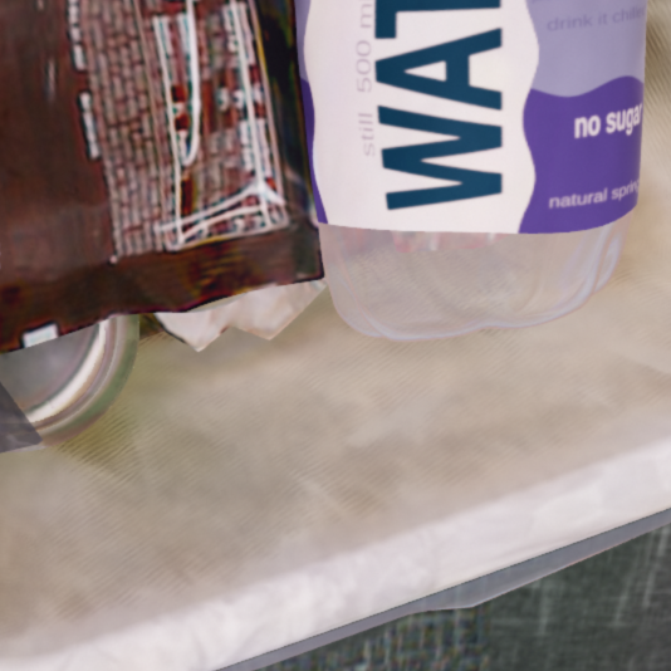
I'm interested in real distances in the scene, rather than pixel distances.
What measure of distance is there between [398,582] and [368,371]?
0.070 m

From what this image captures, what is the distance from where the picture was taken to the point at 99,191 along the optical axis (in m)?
0.227

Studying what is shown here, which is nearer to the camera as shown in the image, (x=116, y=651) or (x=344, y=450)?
(x=116, y=651)

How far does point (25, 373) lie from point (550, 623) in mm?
542

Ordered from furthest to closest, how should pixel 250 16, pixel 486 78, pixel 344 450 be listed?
pixel 344 450 > pixel 250 16 > pixel 486 78

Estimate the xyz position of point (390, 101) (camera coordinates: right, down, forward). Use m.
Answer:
(0.010, -0.044, 0.213)

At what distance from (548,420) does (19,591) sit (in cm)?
11.4

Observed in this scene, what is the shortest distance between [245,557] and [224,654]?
0.019 m

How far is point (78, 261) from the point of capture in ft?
0.730

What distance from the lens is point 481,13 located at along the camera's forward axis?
20.3 cm

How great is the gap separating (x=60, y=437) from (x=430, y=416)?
81mm

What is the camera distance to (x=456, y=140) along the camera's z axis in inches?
8.32

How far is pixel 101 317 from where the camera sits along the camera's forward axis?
23.0cm

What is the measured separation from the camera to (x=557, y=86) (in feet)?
0.682

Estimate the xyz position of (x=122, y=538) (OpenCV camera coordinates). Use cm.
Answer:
(-4.5, 4.3, 24.2)

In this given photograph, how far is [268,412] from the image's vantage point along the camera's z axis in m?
0.272

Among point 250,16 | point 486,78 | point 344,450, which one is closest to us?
point 486,78

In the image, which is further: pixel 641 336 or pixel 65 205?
pixel 641 336

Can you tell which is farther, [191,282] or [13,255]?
[191,282]

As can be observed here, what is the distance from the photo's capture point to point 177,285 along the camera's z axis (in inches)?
9.49

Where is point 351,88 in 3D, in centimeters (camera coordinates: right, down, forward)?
(0.3, -4.8, 21.7)

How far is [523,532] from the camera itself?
8.59 inches
